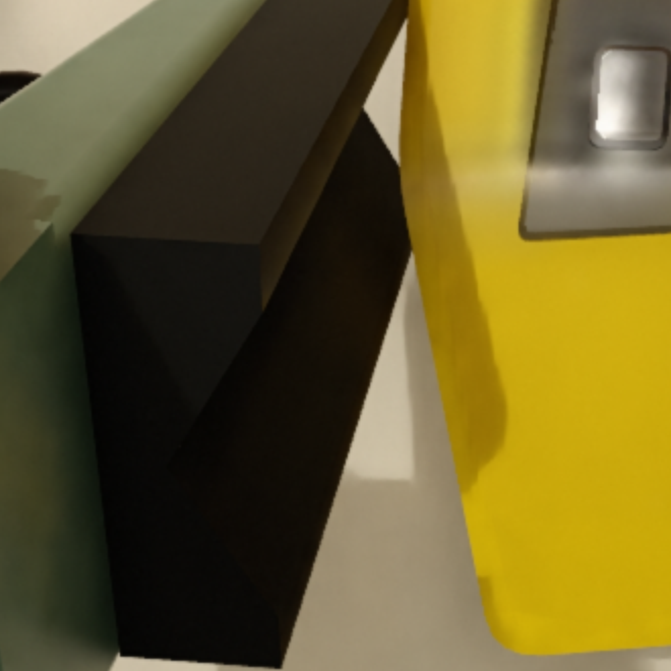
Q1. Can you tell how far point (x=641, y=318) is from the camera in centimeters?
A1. around 9.2 centimeters

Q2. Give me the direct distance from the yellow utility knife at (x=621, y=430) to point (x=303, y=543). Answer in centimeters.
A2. around 3.0 centimeters

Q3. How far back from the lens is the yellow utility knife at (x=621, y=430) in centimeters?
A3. around 9.3 centimeters

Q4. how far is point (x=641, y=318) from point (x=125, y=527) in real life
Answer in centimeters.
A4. around 4.1 centimeters

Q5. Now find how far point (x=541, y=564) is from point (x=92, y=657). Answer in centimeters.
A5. around 3.9 centimeters

